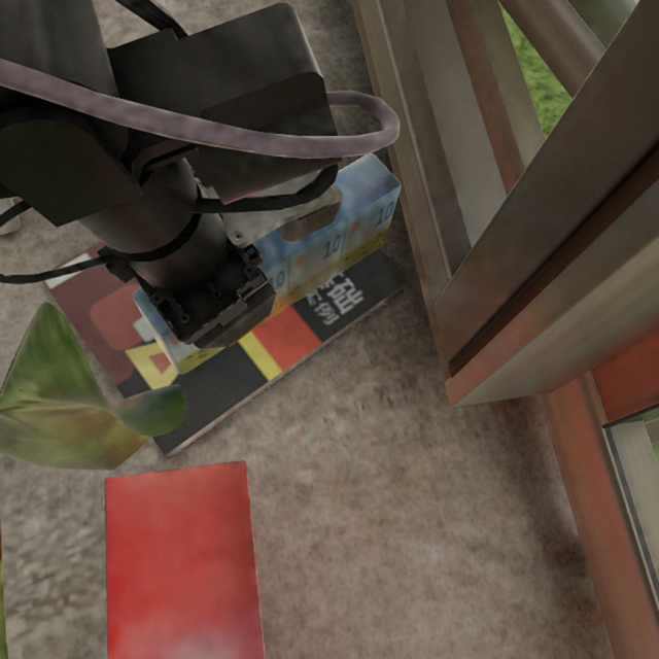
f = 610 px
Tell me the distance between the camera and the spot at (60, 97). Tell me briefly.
Roughly 6.6 in.
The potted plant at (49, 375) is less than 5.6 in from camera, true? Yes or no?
no
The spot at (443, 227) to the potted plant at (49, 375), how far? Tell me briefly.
~12.9 in
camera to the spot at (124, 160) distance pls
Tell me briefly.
Approximately 9.1 in.
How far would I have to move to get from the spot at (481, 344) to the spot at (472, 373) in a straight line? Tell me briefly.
Around 1.3 in.
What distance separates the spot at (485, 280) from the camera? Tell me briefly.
Around 15.4 in.
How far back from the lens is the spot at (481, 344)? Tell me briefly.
Approximately 16.4 in.
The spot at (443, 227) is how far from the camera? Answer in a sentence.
I'd say 18.1 in.
